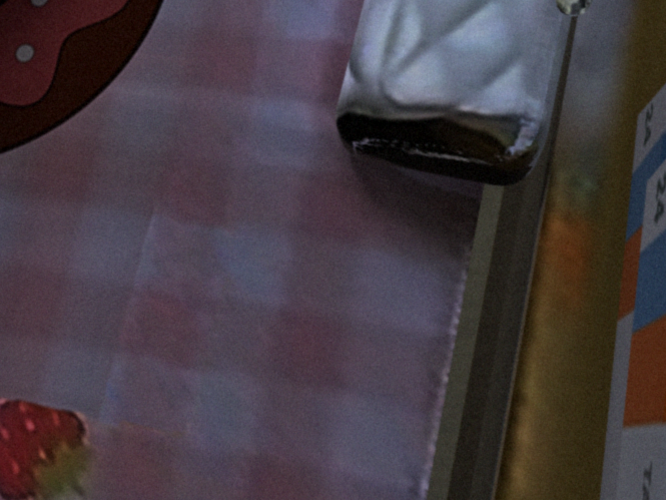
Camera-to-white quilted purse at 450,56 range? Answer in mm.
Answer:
286 millimetres.
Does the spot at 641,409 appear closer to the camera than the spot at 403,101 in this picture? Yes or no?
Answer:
Yes.
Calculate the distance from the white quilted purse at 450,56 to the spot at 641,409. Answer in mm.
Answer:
128 millimetres.
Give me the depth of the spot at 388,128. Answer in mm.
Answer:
290 millimetres.
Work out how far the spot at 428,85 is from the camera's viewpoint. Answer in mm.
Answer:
286 millimetres.
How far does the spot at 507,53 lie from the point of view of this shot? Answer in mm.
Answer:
279 millimetres.
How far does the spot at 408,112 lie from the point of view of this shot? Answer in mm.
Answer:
286 millimetres.
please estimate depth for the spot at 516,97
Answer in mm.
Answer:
274 millimetres.
